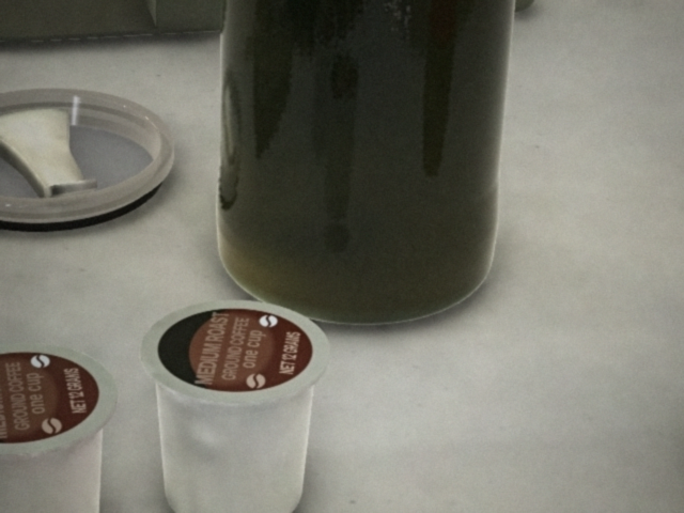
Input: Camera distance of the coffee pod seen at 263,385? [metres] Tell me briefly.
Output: About 0.467m from the camera.
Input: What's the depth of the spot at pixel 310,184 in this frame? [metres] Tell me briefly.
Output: Depth: 0.556m.
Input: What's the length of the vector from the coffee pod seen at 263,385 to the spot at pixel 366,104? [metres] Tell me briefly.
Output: Around 0.109m.
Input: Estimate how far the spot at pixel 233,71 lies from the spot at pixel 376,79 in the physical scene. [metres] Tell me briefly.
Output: Approximately 0.050m.
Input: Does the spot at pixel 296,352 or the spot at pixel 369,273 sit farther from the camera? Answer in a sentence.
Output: The spot at pixel 369,273 is the more distant one.
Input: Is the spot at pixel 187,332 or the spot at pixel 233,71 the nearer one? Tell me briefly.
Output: Looks like the spot at pixel 187,332.
